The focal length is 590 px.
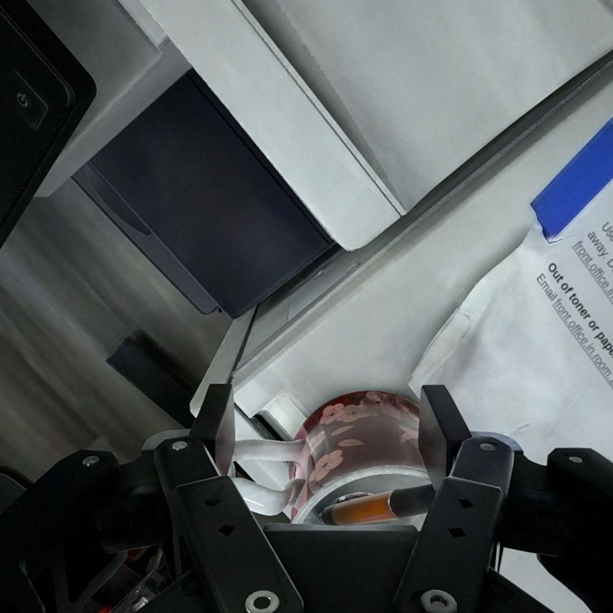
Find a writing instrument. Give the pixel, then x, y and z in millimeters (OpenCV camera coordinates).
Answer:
(368,512), at (29, 97, 277)

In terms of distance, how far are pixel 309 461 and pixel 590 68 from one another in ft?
0.99

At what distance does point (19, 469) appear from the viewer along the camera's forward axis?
139.8 cm

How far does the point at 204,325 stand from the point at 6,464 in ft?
1.90

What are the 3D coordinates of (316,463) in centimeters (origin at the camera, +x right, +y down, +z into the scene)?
(0.5, 7.4, 27.7)

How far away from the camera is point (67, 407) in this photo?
1371 mm

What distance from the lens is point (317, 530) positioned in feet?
0.37

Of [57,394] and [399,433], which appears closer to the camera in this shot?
[399,433]

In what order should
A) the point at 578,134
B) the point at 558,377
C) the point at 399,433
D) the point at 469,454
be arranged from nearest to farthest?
the point at 469,454 < the point at 399,433 < the point at 578,134 < the point at 558,377

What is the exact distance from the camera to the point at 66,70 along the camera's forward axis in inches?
9.65

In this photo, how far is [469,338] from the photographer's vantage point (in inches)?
12.48

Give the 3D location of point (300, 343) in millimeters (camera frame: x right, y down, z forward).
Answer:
(-4, 20, 326)

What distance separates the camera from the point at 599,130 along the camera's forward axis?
0.30 metres

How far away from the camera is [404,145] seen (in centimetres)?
26.9

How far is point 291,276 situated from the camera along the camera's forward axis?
1.580 ft

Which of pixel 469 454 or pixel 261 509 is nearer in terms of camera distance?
pixel 469 454

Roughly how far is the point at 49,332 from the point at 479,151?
117.2 centimetres

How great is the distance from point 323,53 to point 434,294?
13.6 centimetres
